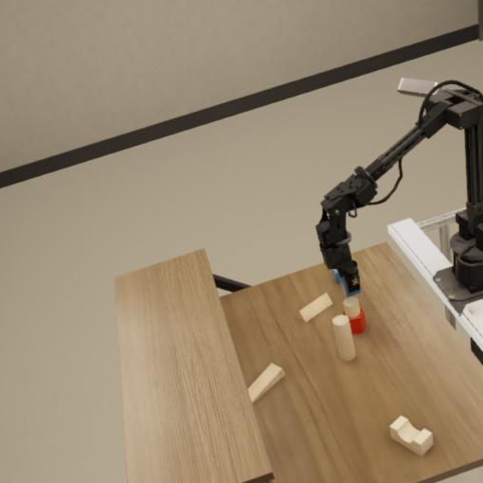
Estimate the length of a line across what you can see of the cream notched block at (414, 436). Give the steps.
Actual size ≈ 6.8 cm
Opposite edges: (392, 423), (430, 446)
Apparent size = √((430 − 392)² + (446 − 423)²) = 44 px
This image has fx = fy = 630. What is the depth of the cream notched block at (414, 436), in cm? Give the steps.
Depth = focal length × actual size ÷ apparent size = 630 × 6.8 ÷ 44 = 97.4 cm
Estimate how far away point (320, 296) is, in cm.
131.5
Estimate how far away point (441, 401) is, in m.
1.060
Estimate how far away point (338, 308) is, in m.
1.311
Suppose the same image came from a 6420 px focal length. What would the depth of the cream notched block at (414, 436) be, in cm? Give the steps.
Depth = focal length × actual size ÷ apparent size = 6420 × 6.8 ÷ 44 = 992.2 cm
